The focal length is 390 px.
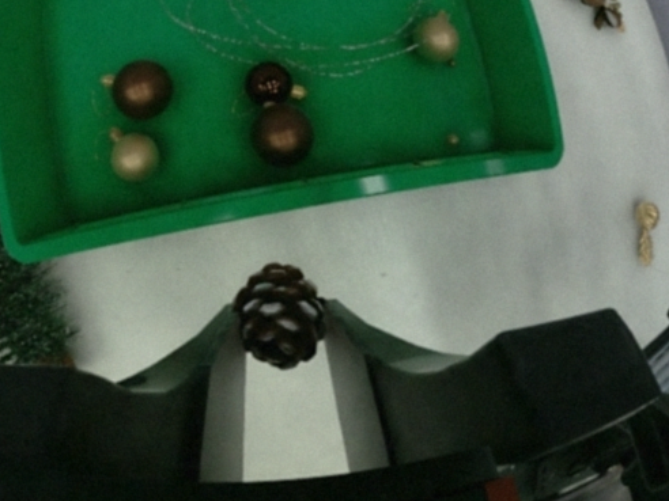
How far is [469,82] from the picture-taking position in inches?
10.51

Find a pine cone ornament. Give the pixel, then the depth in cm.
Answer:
(294, 334), 12.8 cm

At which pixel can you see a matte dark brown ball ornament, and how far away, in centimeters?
(280, 135), 20.6 centimeters

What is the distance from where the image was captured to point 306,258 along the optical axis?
0.891 feet

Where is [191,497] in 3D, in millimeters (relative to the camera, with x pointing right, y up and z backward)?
(-10, -18, -23)

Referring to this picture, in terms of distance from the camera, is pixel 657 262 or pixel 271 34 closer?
pixel 271 34

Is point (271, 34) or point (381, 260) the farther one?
point (381, 260)

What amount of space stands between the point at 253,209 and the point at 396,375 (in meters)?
0.15

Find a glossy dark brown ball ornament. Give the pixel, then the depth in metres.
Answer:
(275, 75), 0.208 metres

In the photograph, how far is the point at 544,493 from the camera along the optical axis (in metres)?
0.36

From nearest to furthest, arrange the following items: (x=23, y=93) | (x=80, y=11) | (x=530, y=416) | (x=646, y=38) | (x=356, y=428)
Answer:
1. (x=530, y=416)
2. (x=356, y=428)
3. (x=23, y=93)
4. (x=80, y=11)
5. (x=646, y=38)

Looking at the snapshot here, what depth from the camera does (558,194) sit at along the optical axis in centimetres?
31.3

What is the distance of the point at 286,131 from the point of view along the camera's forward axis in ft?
0.67

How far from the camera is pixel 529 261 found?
0.32 metres

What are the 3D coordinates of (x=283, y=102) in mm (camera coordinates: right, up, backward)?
(-29, 91, -222)

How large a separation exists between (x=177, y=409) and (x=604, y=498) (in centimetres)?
6.7

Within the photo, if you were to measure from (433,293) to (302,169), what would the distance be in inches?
5.54

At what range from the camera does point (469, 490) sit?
0.03 meters

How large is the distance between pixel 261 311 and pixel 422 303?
0.20 meters

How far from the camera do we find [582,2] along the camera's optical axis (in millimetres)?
290
